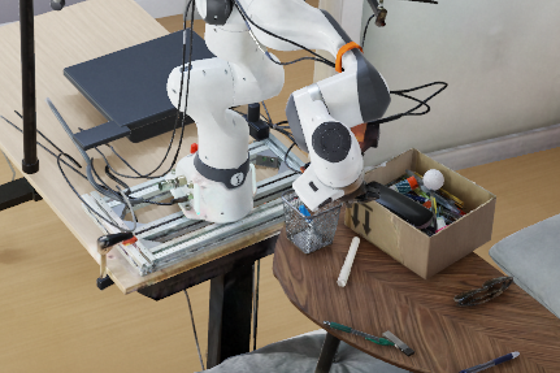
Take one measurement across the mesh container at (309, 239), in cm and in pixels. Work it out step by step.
Physical size ≈ 10.4 cm
Opposite edges: (284, 218), (335, 231)
Apparent size = √((335 - 284)² + (231 - 218)²) = 53 px
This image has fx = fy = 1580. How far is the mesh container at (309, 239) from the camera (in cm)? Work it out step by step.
Distance from the camera = focal length × physical size / apparent size = 1580 × 10.4 / 53 = 310.0 cm
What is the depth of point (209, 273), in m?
3.526
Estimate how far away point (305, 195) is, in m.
2.816
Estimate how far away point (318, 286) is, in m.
3.083
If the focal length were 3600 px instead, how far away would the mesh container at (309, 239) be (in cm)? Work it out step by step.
Distance from the camera = focal length × physical size / apparent size = 3600 × 10.4 / 53 = 706.4 cm
